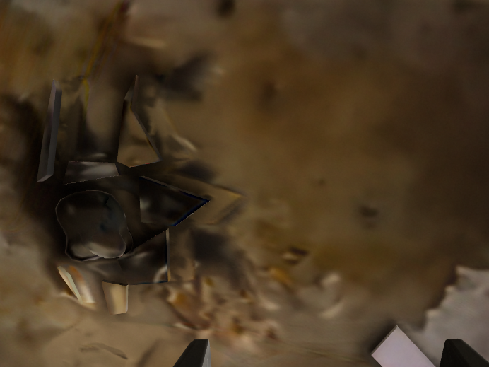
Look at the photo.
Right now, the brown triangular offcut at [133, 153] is 17.0 centimetres from the gripper tips.
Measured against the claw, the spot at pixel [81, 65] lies left.
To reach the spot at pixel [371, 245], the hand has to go right.
